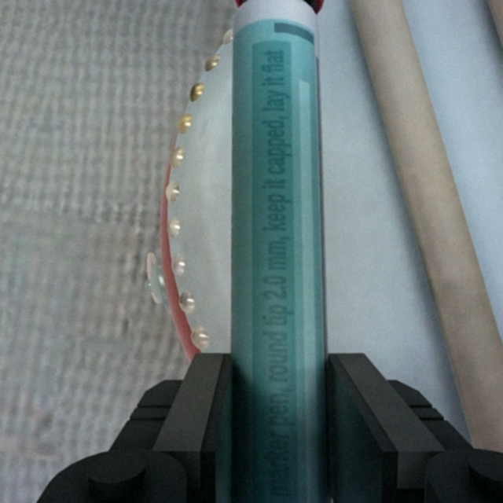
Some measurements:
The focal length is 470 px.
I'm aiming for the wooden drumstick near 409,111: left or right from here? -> right
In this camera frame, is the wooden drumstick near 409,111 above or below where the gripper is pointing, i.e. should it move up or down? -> up
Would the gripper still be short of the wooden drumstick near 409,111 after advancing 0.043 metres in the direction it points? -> yes
